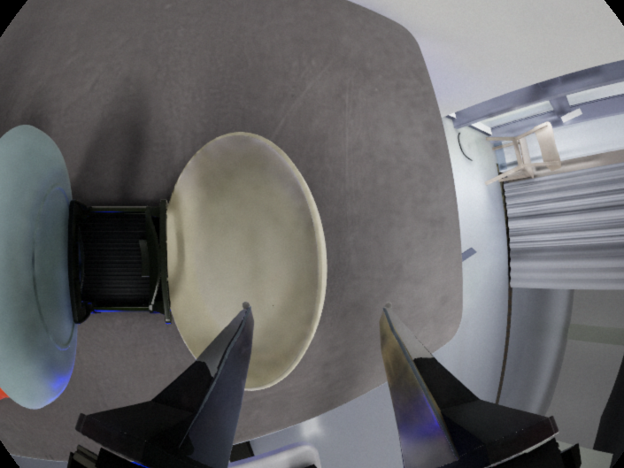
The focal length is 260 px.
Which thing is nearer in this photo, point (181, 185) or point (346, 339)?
point (181, 185)

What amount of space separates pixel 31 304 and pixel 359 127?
1.402 ft

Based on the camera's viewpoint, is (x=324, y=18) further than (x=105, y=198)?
Yes

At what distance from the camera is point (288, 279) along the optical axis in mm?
172

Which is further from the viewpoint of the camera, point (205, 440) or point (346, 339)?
point (346, 339)

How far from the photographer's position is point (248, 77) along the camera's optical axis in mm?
297

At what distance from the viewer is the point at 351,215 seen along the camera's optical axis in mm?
362

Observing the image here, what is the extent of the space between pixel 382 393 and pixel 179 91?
67.64 inches

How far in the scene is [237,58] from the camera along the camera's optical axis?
0.951 feet

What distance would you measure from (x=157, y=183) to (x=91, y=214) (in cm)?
8.3

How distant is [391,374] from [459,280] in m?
0.503

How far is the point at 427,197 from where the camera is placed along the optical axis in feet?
1.470

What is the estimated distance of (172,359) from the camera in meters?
0.241

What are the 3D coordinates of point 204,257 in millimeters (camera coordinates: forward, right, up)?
(231, -102, -22)

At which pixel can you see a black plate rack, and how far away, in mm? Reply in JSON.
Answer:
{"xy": [127, 276], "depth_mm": 220}

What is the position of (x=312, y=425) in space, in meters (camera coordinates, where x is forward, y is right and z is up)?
(1.128, 0.001, -1.038)

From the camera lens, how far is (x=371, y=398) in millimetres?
1315

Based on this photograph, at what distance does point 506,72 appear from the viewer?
2.007 ft
